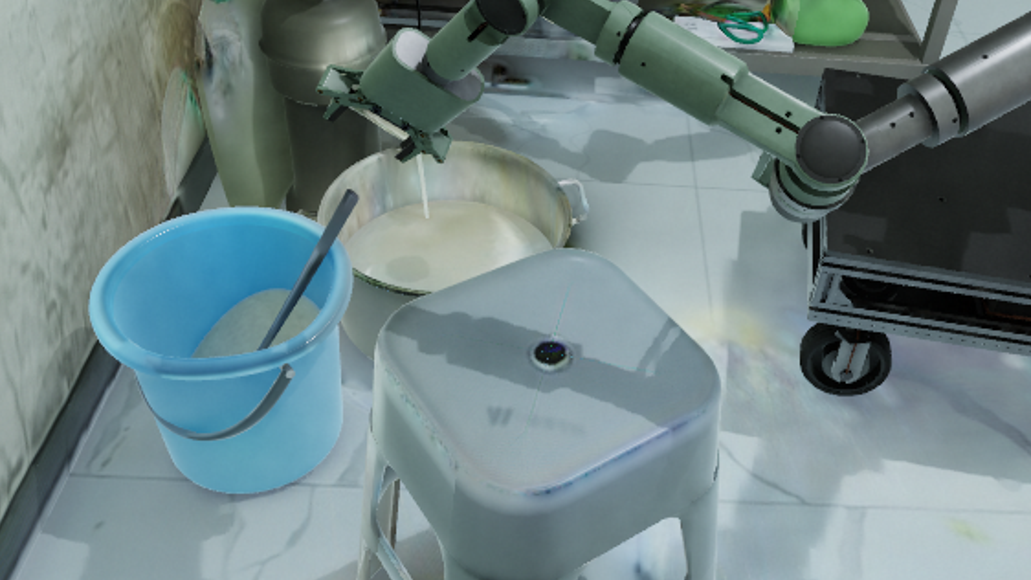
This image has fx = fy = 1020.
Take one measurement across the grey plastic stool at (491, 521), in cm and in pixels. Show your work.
Physical size ≈ 40.4 cm
Edges: (361, 520), (717, 523)
Size in the image = sqrt((717 - 361)^2 + (523 - 520)^2) = 356 px
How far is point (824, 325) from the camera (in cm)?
164.8
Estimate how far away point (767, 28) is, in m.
2.296
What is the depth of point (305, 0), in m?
1.682
